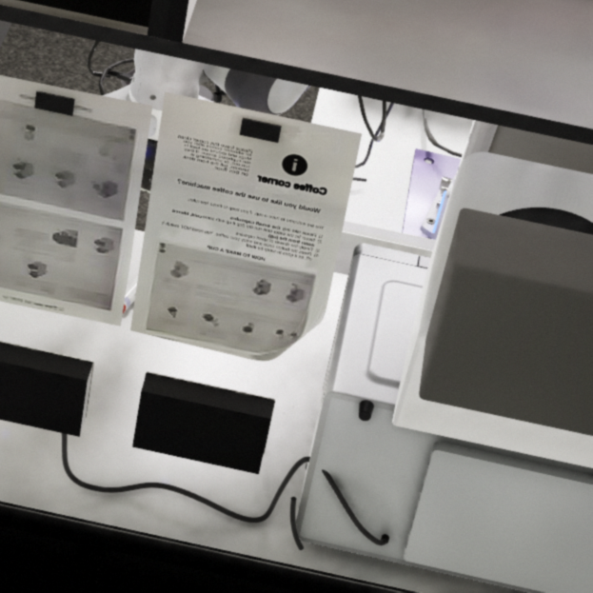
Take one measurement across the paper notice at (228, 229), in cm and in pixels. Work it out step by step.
Physical span ~ 20.3 cm
Endpoints: (147, 213), (337, 252)
Span in the image = sqrt((337 - 147)**2 + (252 - 213)**2) = 194 px
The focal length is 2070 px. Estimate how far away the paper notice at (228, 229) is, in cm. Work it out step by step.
Depth = focal length * physical span / span in the image = 2070 * 20.3 / 194 = 216.6 cm
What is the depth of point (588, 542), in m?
2.352
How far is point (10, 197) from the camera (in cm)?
218.7
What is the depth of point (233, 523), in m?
2.482
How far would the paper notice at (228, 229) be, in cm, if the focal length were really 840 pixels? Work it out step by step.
Depth = focal length * physical span / span in the image = 840 * 20.3 / 194 = 87.9 cm
